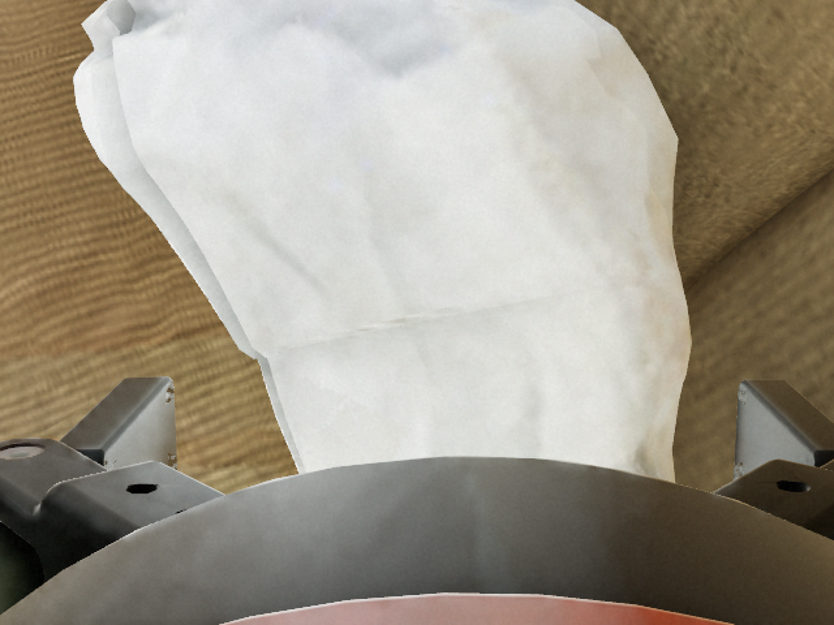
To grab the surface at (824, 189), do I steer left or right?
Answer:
right
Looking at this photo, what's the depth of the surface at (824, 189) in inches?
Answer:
7.7 in
